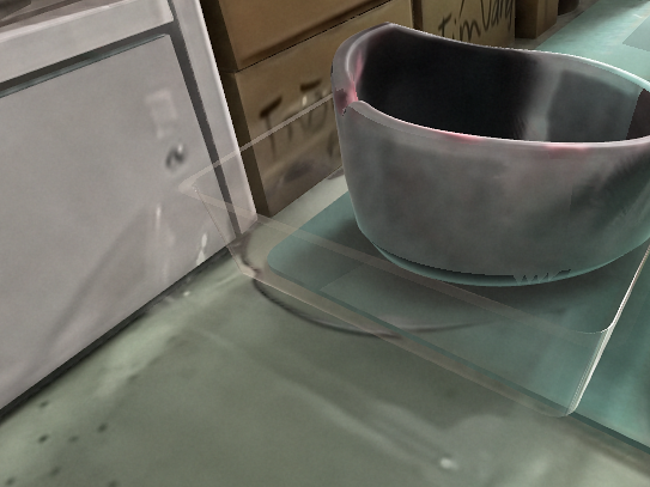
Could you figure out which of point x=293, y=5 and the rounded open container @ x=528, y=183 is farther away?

point x=293, y=5

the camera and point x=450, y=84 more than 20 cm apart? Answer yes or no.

No.

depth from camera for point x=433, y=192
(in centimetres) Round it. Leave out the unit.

11

